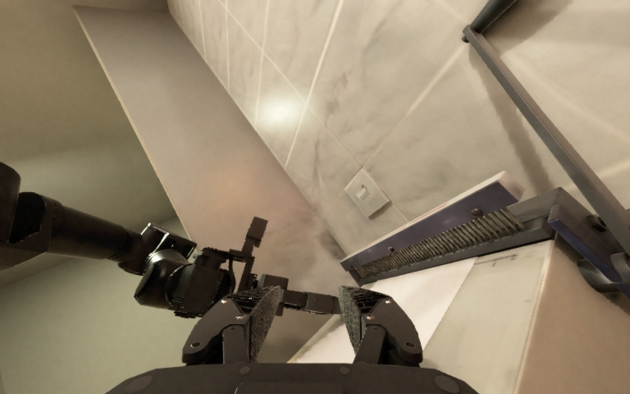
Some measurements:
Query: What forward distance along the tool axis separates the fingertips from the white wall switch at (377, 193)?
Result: About 365 mm
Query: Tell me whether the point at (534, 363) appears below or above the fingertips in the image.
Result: Below
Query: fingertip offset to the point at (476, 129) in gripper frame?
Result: Right: 282 mm, up: 214 mm, forward: 147 mm
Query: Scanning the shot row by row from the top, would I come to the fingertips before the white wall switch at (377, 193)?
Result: No
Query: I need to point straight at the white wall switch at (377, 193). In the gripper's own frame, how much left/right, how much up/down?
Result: Right: 178 mm, up: 130 mm
